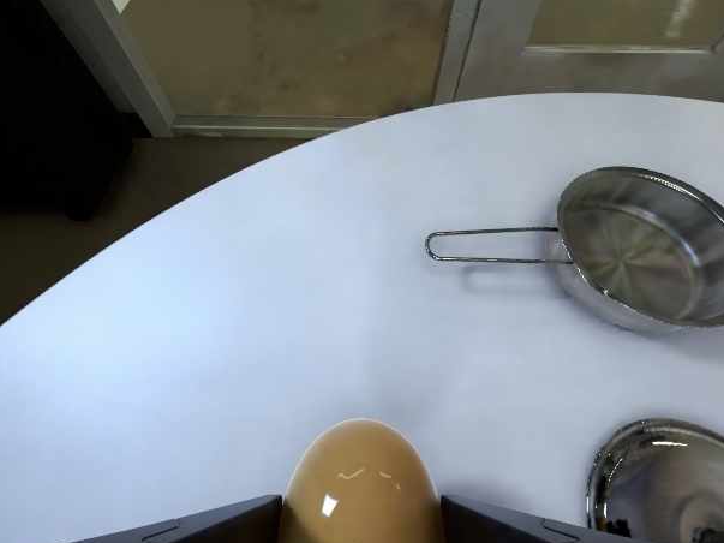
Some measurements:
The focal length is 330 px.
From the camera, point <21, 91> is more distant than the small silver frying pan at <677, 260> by 601 millimetres.
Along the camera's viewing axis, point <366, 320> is 178 millimetres out.
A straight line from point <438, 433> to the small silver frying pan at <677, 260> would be 177 millimetres long.
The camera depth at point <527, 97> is 267 millimetres.
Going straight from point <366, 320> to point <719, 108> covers 334 millimetres.
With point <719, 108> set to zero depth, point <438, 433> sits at -110 millimetres.
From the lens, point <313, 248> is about 199 millimetres away.
